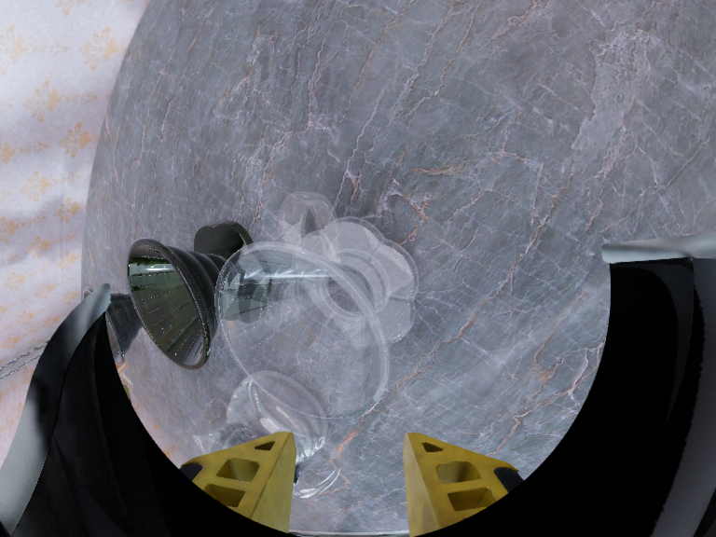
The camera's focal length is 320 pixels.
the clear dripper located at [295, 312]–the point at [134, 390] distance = 64.1cm.
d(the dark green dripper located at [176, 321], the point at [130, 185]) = 20.6cm.
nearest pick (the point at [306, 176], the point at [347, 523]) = The point at [306, 176].
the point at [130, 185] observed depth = 31.3cm.
